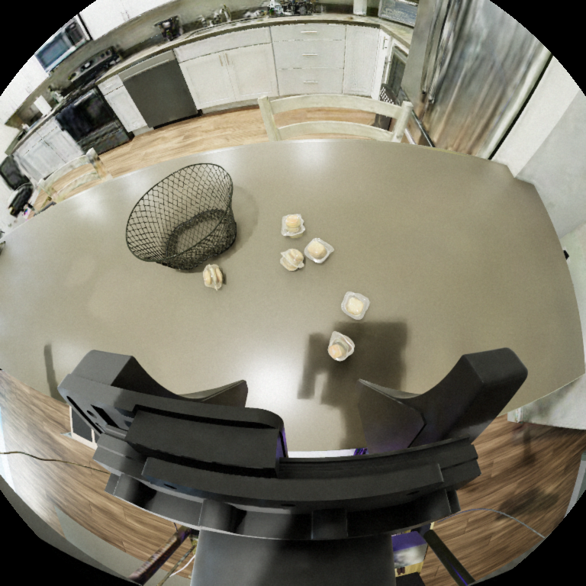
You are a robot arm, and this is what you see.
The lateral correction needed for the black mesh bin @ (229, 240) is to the left.
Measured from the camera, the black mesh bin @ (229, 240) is 410 mm away.
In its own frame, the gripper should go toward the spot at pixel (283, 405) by 24 mm left and 189 mm down.
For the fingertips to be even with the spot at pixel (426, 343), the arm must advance 168 mm.
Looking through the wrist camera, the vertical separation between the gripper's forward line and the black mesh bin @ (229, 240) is 5 mm up.
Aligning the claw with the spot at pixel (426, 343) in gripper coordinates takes 208 mm right and 118 mm down.
